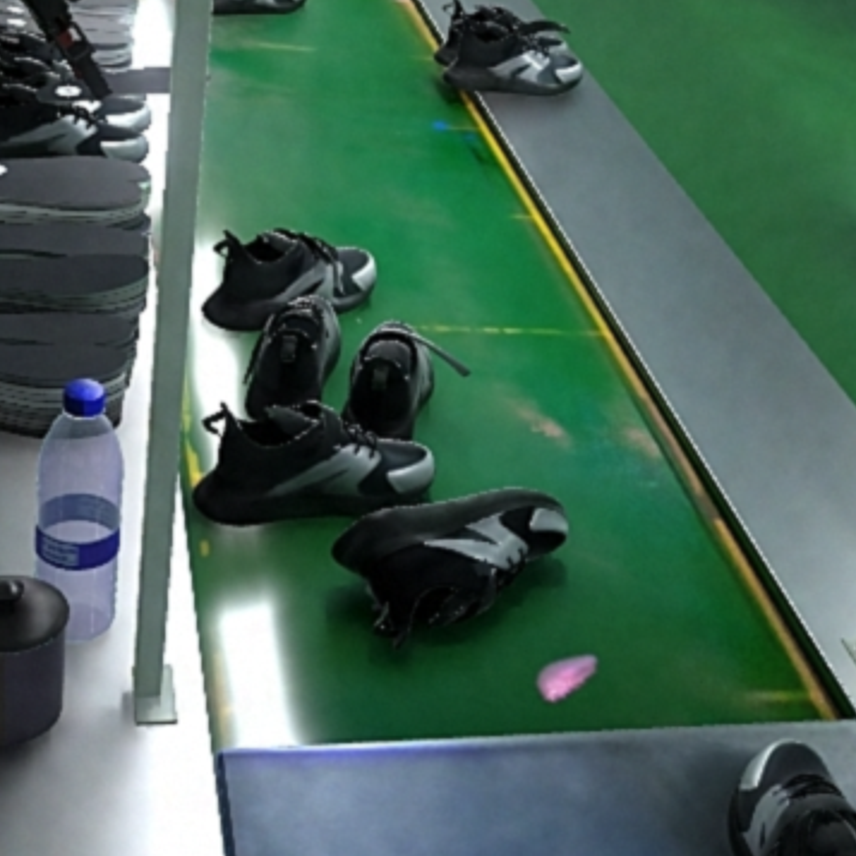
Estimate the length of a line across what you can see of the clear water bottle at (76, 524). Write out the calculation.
Physical size ~ 6.4 cm
Opposite edges: (36, 523), (119, 526)
Size in pixels = sqrt((119 - 36)**2 + (526 - 523)**2) = 83 px
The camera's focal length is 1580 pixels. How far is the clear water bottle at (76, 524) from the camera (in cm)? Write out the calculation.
Depth = focal length * physical size / size in pixels = 1580 * 6.4 / 83 = 121.8 cm
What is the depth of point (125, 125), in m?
2.182
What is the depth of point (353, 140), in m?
2.431
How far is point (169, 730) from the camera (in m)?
1.232
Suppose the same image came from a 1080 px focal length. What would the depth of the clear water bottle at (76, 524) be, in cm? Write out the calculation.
Depth = focal length * physical size / size in pixels = 1080 * 6.4 / 83 = 83.3 cm
